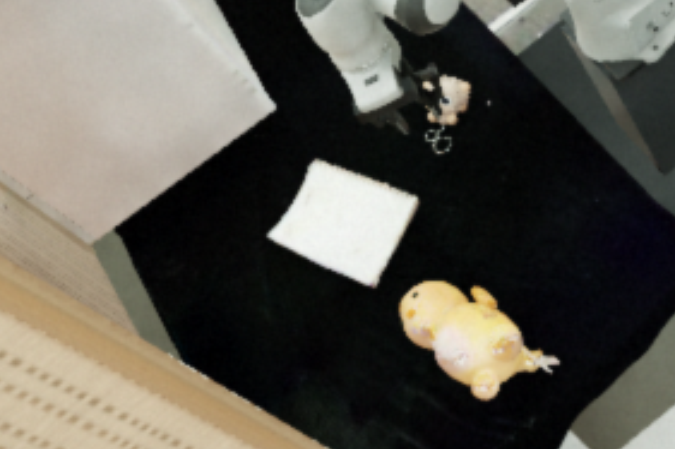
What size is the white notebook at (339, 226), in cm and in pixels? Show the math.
Physical size ≈ 14.9 cm
Edge pixels: (321, 264), (364, 178)
Apparent size = √((364 − 321)² + (264 − 178)²) = 96 px
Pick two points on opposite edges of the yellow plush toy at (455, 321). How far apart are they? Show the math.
Physical size ≈ 17.8 cm
Edge pixels: (418, 285), (511, 376)
Apparent size = √((511 − 418)² + (376 − 285)²) = 130 px
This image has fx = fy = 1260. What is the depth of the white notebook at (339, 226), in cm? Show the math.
Depth = focal length × physical size / apparent size = 1260 × 14.9 / 96 = 195.6 cm
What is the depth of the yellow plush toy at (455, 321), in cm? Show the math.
Depth = focal length × physical size / apparent size = 1260 × 17.8 / 130 = 172.5 cm
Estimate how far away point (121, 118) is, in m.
1.967
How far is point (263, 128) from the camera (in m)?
2.134
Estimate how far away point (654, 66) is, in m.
1.935
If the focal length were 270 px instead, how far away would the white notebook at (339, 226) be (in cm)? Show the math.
Depth = focal length × physical size / apparent size = 270 × 14.9 / 96 = 41.9 cm
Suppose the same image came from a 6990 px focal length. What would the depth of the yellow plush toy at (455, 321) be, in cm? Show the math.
Depth = focal length × physical size / apparent size = 6990 × 17.8 / 130 = 957.1 cm
